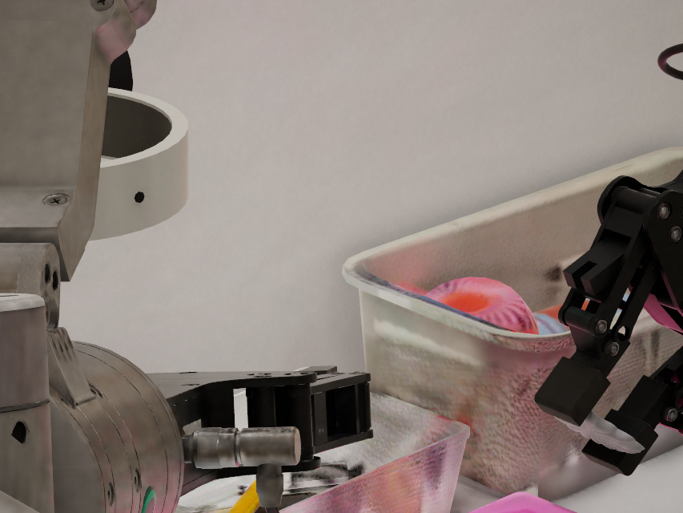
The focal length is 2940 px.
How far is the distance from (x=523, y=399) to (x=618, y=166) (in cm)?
22.4

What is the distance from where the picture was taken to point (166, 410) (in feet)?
2.219

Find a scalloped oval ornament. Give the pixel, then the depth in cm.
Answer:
[621, 443], 95.9 cm

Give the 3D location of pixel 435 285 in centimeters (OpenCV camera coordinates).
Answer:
(4.3, 1.3, 133.3)

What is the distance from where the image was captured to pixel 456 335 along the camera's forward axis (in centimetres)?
124.0

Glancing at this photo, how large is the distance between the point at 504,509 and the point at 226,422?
1.587ft

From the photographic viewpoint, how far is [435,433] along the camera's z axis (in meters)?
1.232

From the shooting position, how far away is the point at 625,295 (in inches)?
54.04

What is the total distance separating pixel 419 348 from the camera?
49.65 inches

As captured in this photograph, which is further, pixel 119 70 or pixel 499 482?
pixel 499 482

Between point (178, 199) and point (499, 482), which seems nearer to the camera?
point (178, 199)

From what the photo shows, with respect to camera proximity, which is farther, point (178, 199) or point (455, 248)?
point (455, 248)

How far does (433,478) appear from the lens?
47.74 inches

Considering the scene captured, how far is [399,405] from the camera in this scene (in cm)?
124.4

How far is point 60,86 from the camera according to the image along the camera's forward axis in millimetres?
653

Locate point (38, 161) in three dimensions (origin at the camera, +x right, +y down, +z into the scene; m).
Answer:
(-0.067, -0.021, 0.647)

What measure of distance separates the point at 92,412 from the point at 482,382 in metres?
0.624

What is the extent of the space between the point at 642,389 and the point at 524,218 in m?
0.389
